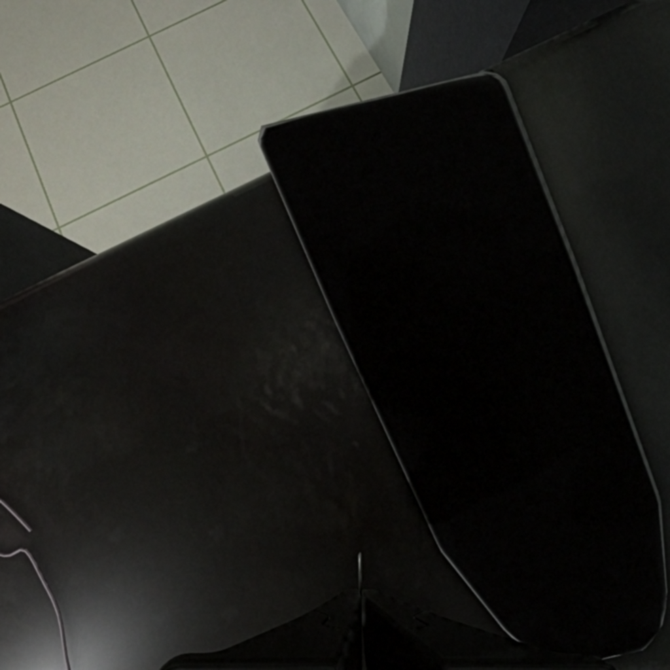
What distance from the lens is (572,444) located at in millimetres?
140

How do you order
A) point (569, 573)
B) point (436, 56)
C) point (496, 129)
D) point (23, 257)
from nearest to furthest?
point (569, 573)
point (496, 129)
point (23, 257)
point (436, 56)

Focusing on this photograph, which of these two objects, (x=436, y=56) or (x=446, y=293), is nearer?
(x=446, y=293)

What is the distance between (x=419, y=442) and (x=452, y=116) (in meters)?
0.138

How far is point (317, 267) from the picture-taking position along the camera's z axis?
6.21 inches

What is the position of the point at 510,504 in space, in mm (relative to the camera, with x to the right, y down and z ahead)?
(65, 63, 138)

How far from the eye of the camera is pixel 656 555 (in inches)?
5.32

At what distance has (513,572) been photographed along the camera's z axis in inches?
5.34

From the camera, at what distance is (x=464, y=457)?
0.466 ft

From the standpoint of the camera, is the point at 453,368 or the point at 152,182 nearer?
the point at 453,368

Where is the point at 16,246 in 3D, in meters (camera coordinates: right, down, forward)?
(-0.321, -0.089, 0.373)

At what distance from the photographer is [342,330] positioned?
15.4cm

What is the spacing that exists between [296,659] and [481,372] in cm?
11.4

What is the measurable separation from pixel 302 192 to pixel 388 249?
4.5 cm

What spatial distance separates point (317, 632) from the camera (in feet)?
0.228

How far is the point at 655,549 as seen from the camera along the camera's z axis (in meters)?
0.135
